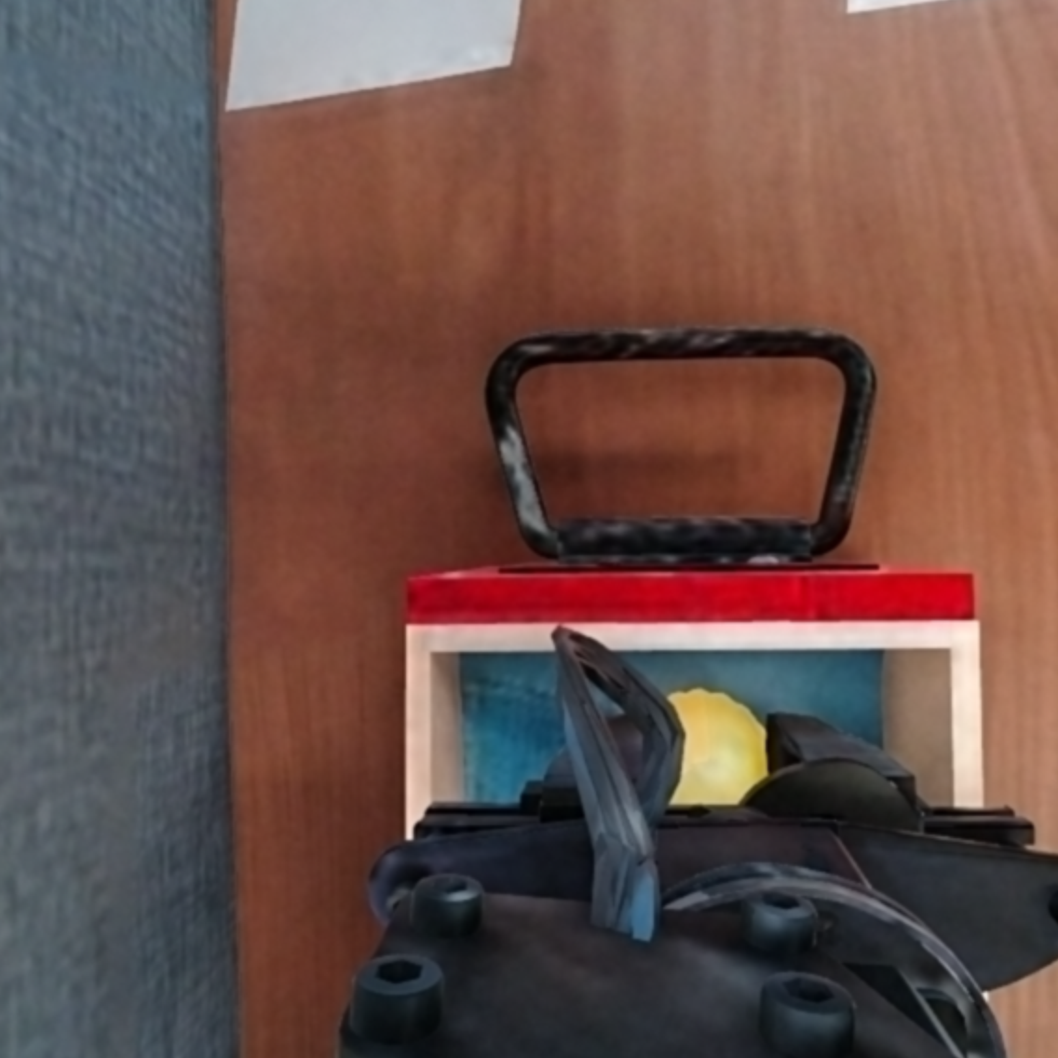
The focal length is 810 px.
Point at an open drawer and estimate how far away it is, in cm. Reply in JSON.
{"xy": [664, 589], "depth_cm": 15.7}
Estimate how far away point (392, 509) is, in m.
0.244
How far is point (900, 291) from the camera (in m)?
0.243
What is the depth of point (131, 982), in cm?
21.0
